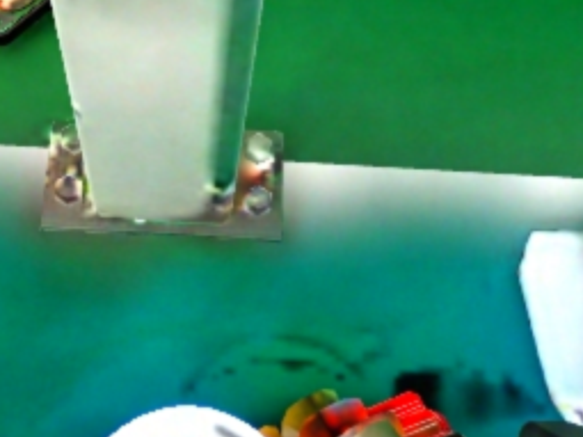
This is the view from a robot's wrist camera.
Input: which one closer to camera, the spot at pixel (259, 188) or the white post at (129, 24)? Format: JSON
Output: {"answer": "white post at (129, 24)"}
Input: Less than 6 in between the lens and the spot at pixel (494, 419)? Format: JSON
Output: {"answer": false}
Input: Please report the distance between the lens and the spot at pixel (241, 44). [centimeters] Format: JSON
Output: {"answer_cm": 21.5}
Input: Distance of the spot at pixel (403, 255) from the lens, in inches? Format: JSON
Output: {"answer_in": 12.8}
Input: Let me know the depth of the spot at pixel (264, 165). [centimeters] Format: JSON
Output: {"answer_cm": 33.0}
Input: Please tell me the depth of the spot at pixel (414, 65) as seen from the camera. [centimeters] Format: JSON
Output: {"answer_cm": 36.4}
